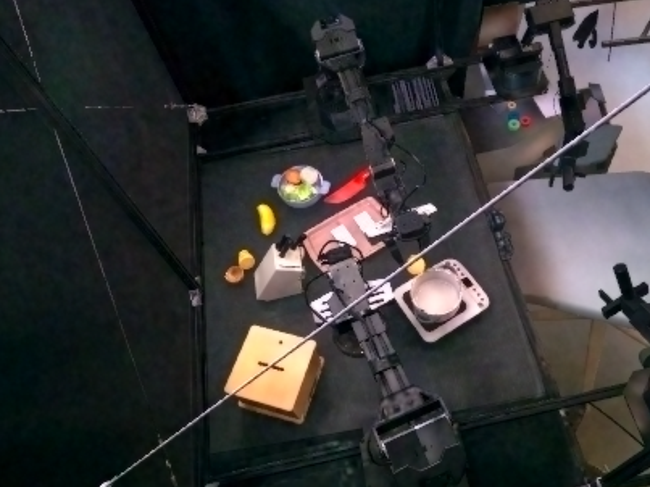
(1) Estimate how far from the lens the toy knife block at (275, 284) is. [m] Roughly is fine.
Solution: 1.3 m.
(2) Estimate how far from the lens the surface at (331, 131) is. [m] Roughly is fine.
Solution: 1.6 m.
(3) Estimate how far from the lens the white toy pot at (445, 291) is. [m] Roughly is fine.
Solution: 1.3 m.
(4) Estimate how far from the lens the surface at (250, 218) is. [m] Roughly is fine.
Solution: 1.5 m.
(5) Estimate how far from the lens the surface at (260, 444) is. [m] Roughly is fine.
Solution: 1.2 m.
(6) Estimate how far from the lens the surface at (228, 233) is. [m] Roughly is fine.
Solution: 1.5 m.
